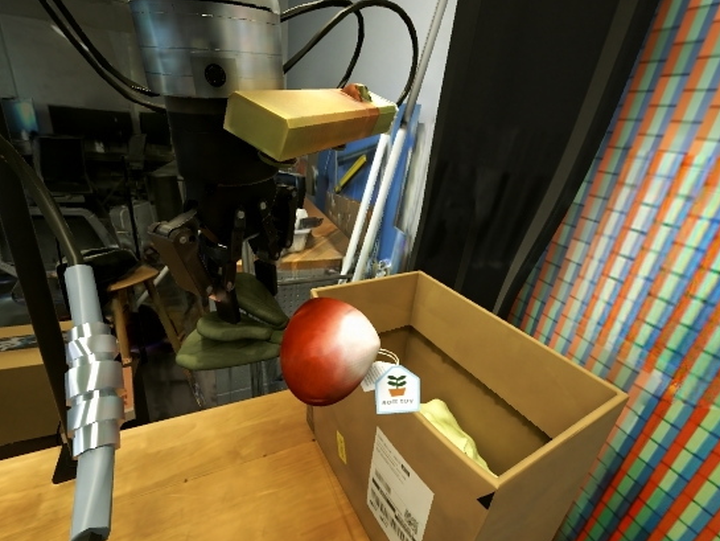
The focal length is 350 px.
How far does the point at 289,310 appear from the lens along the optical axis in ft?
4.57

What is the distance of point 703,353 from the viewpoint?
52.4 centimetres

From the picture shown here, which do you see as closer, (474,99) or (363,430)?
(363,430)

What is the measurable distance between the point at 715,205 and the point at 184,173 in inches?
26.62

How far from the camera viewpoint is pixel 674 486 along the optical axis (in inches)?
22.17

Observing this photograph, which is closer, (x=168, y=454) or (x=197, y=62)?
(x=197, y=62)

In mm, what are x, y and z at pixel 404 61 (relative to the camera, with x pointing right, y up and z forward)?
(172, 806, 1355)

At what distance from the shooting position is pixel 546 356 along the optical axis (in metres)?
0.52

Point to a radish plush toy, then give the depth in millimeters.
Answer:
(338, 357), 241 millimeters

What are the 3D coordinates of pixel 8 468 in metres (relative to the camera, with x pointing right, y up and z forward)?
(-0.588, -0.332, 0.567)

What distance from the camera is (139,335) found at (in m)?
1.92

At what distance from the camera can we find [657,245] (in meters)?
0.57

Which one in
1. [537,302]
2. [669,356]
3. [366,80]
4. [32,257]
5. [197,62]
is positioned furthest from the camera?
[366,80]

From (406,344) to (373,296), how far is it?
0.19 m

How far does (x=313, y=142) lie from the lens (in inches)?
7.42

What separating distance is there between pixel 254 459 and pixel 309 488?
0.12 metres

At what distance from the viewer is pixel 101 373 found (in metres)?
0.10

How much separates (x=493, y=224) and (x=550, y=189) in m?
0.14
